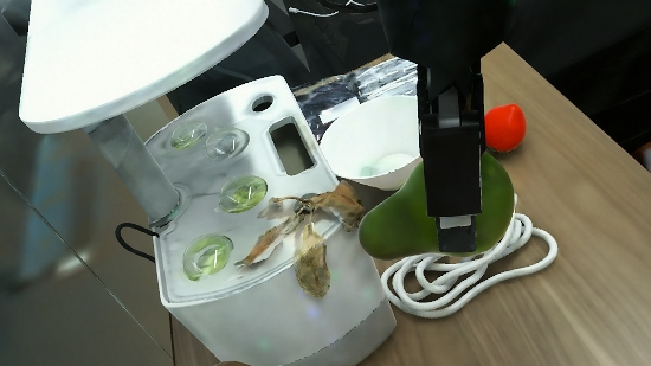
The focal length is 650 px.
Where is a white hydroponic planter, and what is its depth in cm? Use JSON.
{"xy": [91, 46], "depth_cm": 39.5}
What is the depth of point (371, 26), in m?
1.303
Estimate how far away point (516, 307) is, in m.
0.513
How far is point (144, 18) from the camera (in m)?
0.397
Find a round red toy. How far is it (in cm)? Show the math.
Pixel: (508, 120)
Opposite edges: (504, 105), (507, 152)
Span in the image = √((507 - 504)² + (152 - 105)²) = 47 px
Real span ≈ 4.5 cm
Depth = focal length · real span / span in the image = 650 · 4.5 / 47 = 62.2 cm
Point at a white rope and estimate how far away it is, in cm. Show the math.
Pixel: (501, 249)
Opposite edges: (398, 307), (535, 227)
Span in the image = √((535 - 398)² + (307 - 227)²) = 159 px
Real span ≈ 13.2 cm
Depth = focal length · real span / span in the image = 650 · 13.2 / 159 = 54.0 cm
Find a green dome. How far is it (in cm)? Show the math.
Pixel: (205, 249)
Opposite edges: (185, 276), (225, 236)
Span in the image = √((225 - 185)² + (276 - 236)²) = 57 px
Real span ≈ 4.1 cm
Depth = focal length · real span / span in the image = 650 · 4.1 / 57 = 46.8 cm
